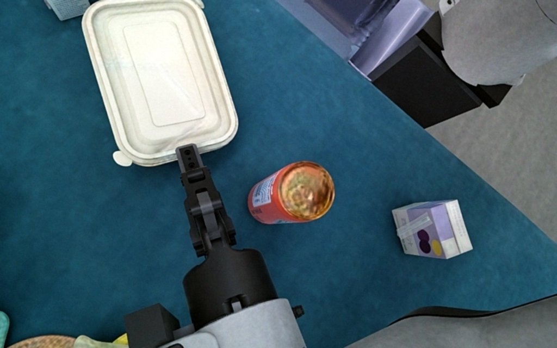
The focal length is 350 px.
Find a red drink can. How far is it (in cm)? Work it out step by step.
Location: (279, 197)
Edges: (289, 164), (292, 222)
Apparent size = sqrt((292 - 289)^2 + (222 - 164)^2) = 58 px
True size: about 5.6 cm
Distance = focal length * true size / apparent size = 350 * 5.6 / 58 = 33.8 cm
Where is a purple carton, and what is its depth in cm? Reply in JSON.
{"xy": [437, 227], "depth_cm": 41.5}
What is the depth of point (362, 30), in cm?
68.7
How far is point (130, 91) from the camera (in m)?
0.365
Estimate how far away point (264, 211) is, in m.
0.375
